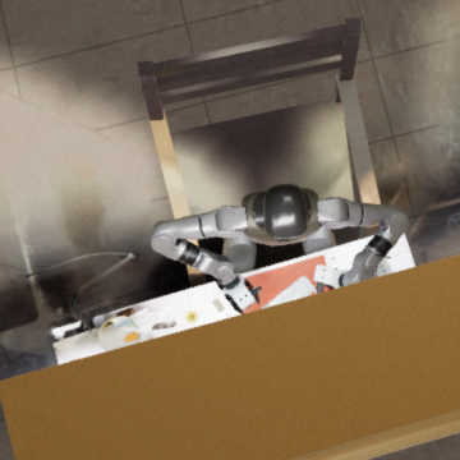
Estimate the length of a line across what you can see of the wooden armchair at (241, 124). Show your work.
Real span: about 62.1 cm
Endpoints: (153, 134), (361, 111)
Span in pixels = sqrt((361 - 153)^2 + (134 - 111)^2) = 209 px
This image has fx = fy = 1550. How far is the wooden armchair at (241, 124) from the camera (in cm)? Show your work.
Depth = focal length * real span / span in pixels = 1550 * 62.1 / 209 = 460.6 cm
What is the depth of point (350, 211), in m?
4.160
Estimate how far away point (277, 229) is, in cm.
393.2
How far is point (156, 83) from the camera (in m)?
4.301
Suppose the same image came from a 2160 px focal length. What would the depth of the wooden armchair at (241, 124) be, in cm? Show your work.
Depth = focal length * real span / span in pixels = 2160 * 62.1 / 209 = 641.8 cm
